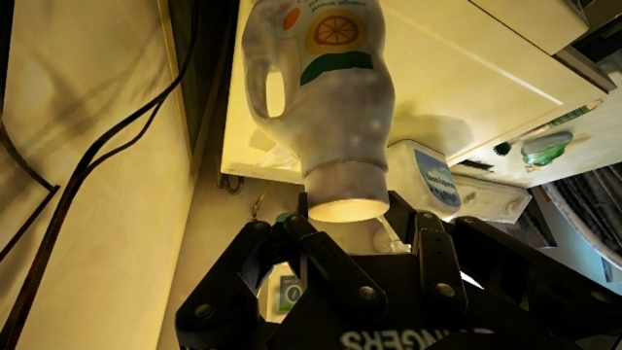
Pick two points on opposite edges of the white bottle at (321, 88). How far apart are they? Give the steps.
Real size ≈ 12.5 cm
Endpoints: (245, 96), (392, 82)
Apparent size = √((392 − 245)² + (96 − 82)²) = 148 px
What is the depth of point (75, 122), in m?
0.187
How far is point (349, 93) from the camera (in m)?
0.157
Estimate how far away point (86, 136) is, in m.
0.204
